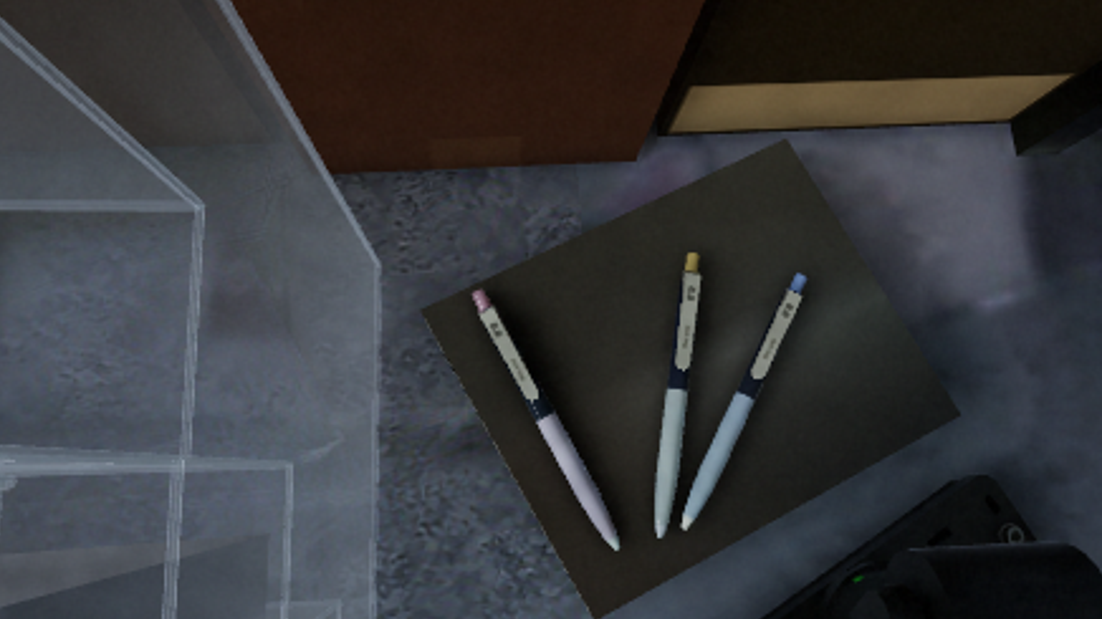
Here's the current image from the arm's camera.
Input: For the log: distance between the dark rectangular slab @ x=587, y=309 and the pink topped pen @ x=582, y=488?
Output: 9.2 cm
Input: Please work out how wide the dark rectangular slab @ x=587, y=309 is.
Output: Roughly 22.0 cm.
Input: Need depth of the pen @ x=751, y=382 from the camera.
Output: Looks like 43.3 cm.
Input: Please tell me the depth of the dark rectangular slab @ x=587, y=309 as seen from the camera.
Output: Close to 44.2 cm.
